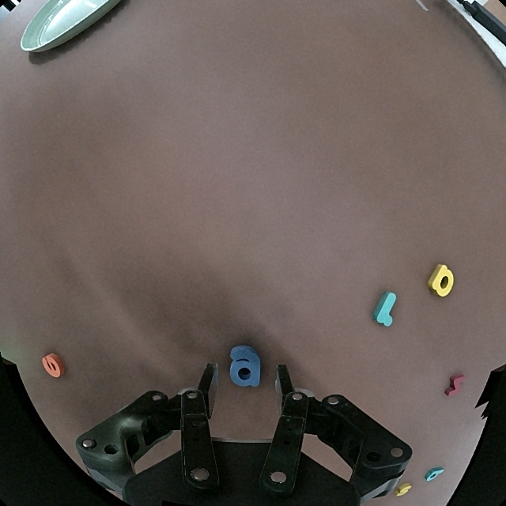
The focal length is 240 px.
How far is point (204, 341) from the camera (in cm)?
17.9
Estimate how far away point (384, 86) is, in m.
0.17
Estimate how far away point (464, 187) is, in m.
0.17
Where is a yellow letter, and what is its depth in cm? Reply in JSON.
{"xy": [443, 270], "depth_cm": 16.8}
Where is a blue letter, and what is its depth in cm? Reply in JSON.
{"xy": [239, 356], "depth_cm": 17.1}
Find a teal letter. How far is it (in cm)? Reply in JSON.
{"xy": [387, 320], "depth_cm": 17.0}
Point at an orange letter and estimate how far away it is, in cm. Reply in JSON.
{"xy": [57, 365], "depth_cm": 17.3}
